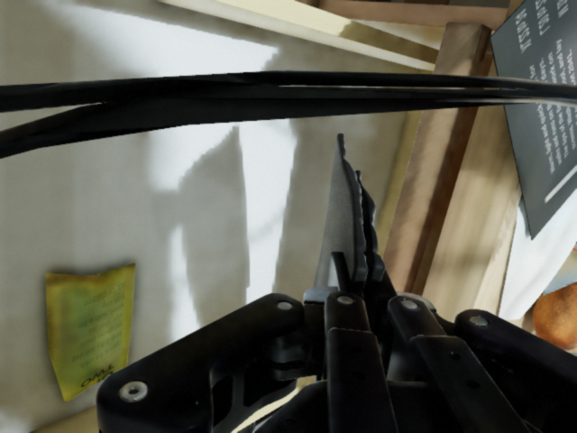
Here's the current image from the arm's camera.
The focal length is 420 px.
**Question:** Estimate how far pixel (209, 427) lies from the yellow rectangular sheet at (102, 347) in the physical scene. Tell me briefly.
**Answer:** It's about 0.273 m.

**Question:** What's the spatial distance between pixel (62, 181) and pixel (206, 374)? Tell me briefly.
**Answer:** Roughly 0.220 m in a straight line.

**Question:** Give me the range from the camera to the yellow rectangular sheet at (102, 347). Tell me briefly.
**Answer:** Approximately 0.316 m.

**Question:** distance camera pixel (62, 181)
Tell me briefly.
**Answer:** Roughly 0.263 m from the viewpoint.

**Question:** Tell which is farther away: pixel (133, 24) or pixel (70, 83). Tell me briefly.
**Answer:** Pixel (133, 24), I'd say.

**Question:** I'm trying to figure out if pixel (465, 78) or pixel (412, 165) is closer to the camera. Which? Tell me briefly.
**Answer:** The nearer one is pixel (465, 78).

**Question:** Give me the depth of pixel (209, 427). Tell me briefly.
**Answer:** I'd say 0.080 m.

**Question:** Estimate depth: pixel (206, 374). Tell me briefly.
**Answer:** That's 0.089 m.

